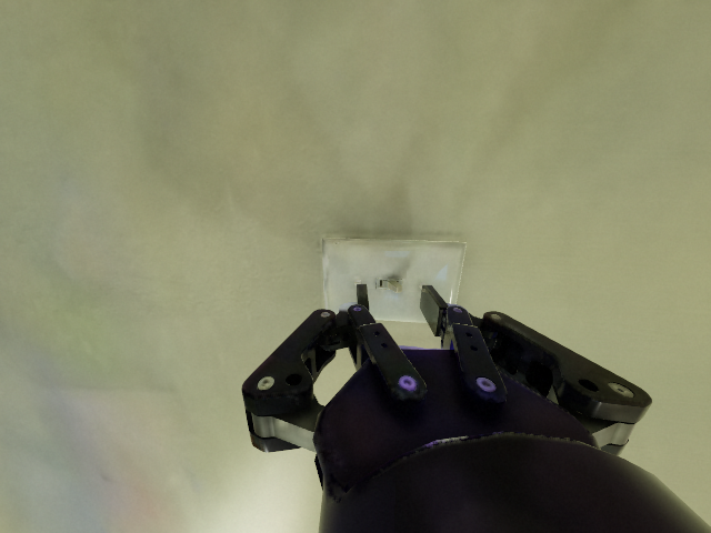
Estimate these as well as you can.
Q1. What's the extra depth of point (426, 7) beyond point (284, 402)?
[A] 7.0 cm
[B] 11.7 cm
A1. A

Q2. Which lies at a shorter distance from the camera: point (7, 528) or point (603, 428)?
[A] point (7, 528)
[B] point (603, 428)
A2. B

Q3. How far does the camera sit from point (483, 182)?
[A] 30.0 cm
[B] 16.6 cm
[C] 9.1 cm
[D] 5.0 cm
A3. B

Q4. From this vantage point, how far off is point (524, 423)?
[A] 6.2 cm
[B] 11.8 cm
A4. A

Q5. what depth is point (654, 392) at
[A] 5.4 cm
[B] 39.0 cm
[C] 10.5 cm
[D] 20.2 cm
A5. D

Q6. How far does point (284, 402) sit from point (483, 182)?
[A] 37.3 cm
[B] 19.3 cm
A6. B

Q7. Say how far point (426, 7) is from point (603, 428).
[A] 34.8 cm
[B] 23.8 cm
A7. B

